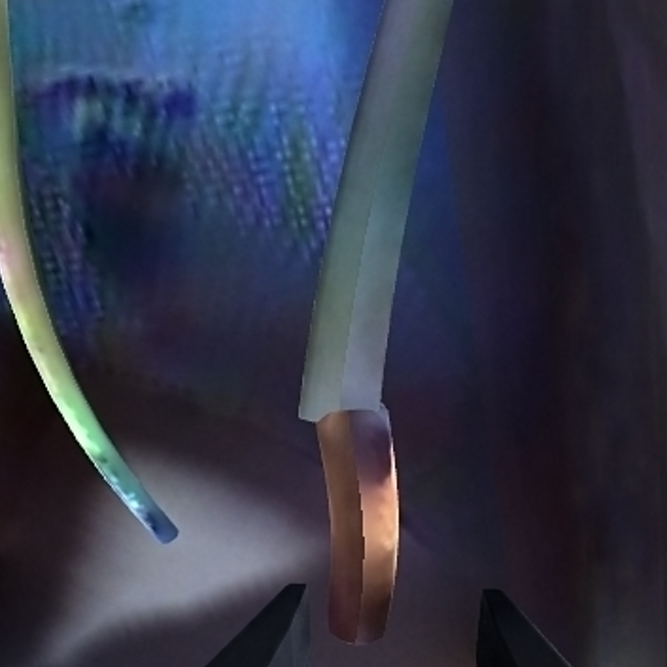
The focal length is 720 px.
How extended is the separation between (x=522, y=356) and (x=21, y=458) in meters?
0.10

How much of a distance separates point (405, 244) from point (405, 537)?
0.198 ft

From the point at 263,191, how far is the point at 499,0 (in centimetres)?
4.6

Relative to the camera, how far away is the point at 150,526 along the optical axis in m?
0.14

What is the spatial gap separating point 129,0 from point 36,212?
0.04 m

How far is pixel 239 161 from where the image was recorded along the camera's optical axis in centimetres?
12.6

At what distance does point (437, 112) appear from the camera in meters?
0.12

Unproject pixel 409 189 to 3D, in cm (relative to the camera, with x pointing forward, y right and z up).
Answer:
(10.4, 1.1, 2.0)

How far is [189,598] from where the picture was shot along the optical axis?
0.508 ft

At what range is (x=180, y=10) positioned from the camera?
0.12 metres

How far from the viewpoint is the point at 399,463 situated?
141mm

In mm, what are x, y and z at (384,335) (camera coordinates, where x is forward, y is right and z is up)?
(115, 8, -1)

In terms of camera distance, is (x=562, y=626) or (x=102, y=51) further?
(x=562, y=626)

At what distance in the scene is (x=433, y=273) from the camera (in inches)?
5.06

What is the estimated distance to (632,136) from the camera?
80 mm

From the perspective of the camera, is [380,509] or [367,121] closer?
[367,121]
